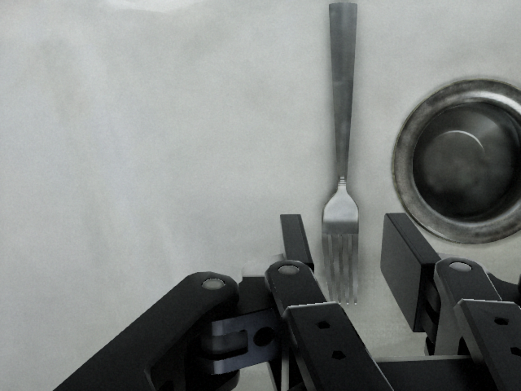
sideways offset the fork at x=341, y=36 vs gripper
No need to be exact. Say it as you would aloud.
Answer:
three centimetres right
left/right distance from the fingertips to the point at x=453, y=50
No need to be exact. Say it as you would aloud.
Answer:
eleven centimetres right
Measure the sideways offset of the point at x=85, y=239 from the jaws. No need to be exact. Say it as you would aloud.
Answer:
thirteen centimetres left
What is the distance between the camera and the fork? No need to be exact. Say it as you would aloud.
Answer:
thirty-five centimetres
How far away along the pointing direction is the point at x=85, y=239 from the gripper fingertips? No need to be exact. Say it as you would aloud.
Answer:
thirteen centimetres
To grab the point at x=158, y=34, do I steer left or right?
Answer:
left
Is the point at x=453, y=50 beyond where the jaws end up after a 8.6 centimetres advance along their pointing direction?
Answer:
yep
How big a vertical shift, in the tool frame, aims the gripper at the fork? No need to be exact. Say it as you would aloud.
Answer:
six centimetres up
